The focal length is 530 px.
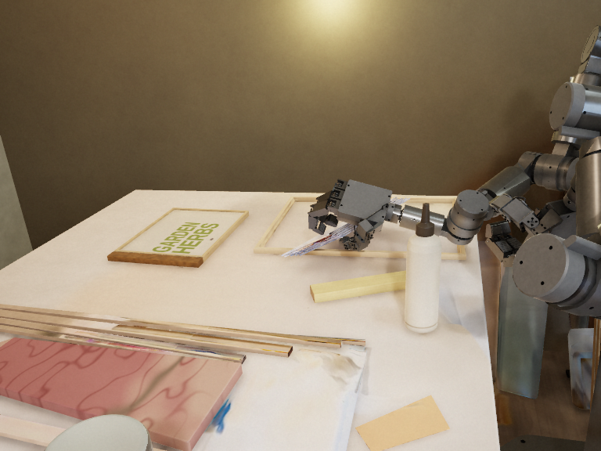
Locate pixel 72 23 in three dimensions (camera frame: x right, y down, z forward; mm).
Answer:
(-1029, -909, 2391)

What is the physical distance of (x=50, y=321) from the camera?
1069mm

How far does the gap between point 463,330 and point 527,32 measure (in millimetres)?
1421

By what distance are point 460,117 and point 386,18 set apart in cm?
48.4

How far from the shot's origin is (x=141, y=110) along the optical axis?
2.467m

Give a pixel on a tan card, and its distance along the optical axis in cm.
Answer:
(427, 422), 77.0 cm

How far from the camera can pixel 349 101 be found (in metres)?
2.205

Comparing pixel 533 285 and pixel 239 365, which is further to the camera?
pixel 239 365

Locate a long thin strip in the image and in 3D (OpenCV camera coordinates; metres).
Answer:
(242, 358), at (-0.098, 0.224, 0.894)

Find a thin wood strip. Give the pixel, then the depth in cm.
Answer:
(21, 308), 113.8 cm

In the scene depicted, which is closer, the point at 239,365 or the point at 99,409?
the point at 99,409

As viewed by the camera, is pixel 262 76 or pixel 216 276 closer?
pixel 216 276

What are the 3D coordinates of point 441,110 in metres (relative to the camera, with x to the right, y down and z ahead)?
(0.566, -0.462, 2.124)

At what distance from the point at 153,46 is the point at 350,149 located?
976mm

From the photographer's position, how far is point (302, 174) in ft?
7.810

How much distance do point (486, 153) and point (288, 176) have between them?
2.788 feet

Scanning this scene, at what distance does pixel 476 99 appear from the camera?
2.074 metres

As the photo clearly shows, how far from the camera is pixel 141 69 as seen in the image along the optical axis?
238.9cm

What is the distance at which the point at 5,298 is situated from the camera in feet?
4.037

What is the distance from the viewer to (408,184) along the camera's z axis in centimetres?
227.3
